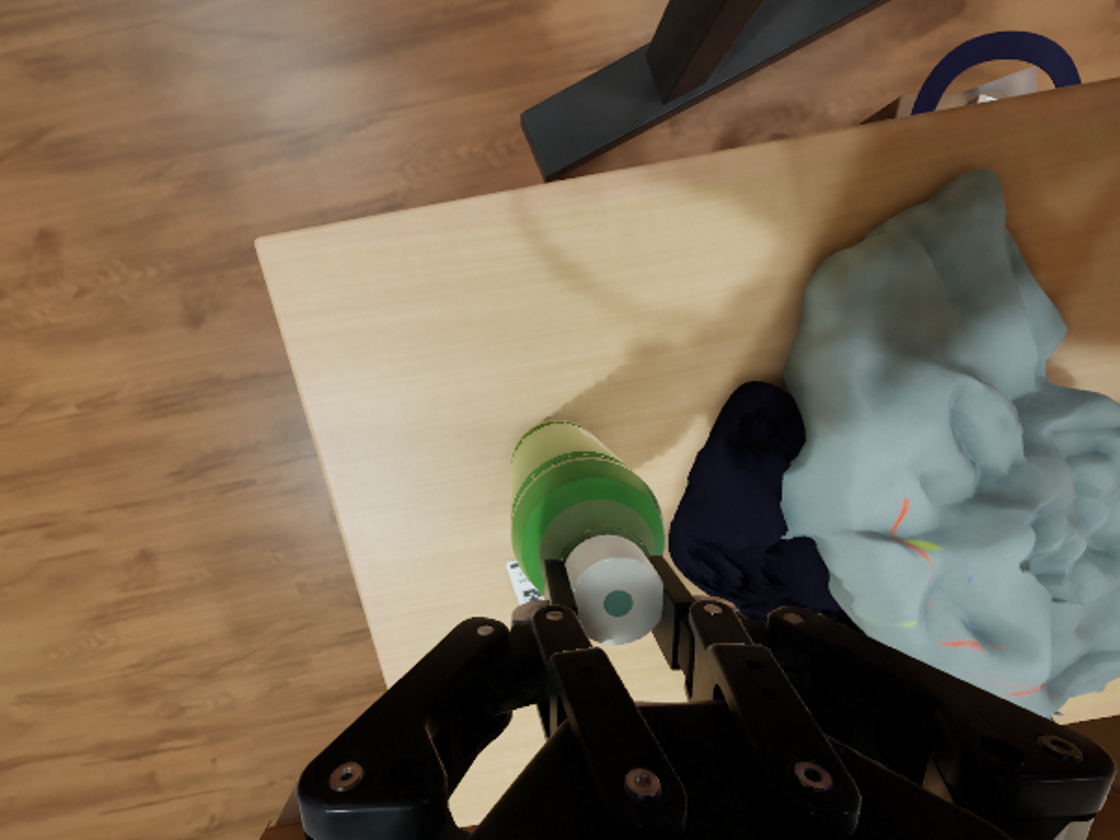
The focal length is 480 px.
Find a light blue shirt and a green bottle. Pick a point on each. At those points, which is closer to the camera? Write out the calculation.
Light blue shirt: pixel (996, 554), depth ~ 25.3 cm
Green bottle: pixel (593, 495), depth ~ 17.8 cm
Compare the depths: 17.8 < 25.3
Closer: green bottle
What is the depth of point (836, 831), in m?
0.067
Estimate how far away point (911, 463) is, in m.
0.276
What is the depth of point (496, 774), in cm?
41.8
